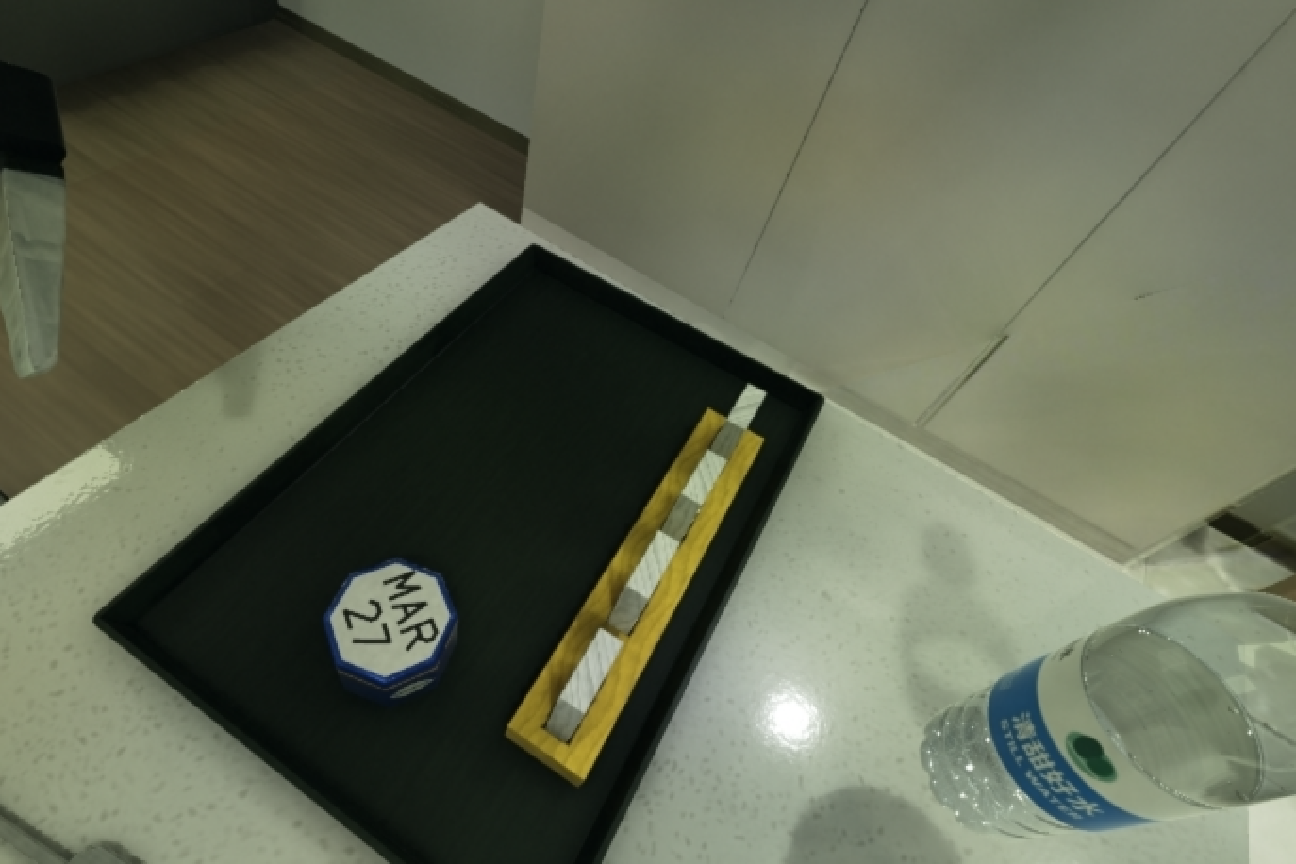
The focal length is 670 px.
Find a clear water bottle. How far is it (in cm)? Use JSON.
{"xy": [1213, 702], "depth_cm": 20.8}
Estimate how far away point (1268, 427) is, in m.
1.174
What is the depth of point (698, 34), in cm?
131.6
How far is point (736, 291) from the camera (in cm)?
163.4
